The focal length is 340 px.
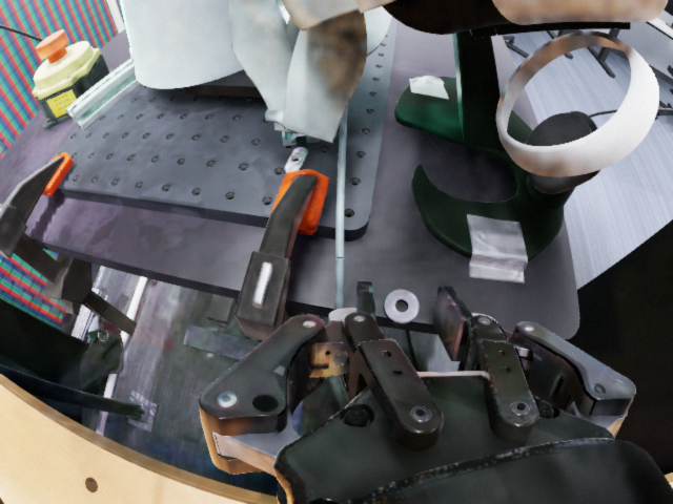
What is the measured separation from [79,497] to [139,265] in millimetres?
150

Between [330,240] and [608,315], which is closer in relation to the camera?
[330,240]

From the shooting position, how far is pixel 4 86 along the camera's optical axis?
19.27 inches

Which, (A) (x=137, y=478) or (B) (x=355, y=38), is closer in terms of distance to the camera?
(A) (x=137, y=478)

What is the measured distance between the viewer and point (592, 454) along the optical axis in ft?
0.104

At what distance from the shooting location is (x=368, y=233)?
0.678ft

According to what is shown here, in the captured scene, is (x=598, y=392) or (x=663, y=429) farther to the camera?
(x=663, y=429)

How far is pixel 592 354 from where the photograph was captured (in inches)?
22.03

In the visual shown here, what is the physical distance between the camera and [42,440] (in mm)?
121

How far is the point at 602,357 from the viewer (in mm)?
527

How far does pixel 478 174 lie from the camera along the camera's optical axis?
0.233 m

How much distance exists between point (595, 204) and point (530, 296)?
1.630 metres

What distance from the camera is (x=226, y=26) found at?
20.1cm

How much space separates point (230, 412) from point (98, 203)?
0.768ft

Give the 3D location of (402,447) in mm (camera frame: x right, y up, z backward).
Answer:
(15, -45, -67)

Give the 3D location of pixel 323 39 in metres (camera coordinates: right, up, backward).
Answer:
(-0.007, 0.114, -0.156)

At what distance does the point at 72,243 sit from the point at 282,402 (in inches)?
9.05
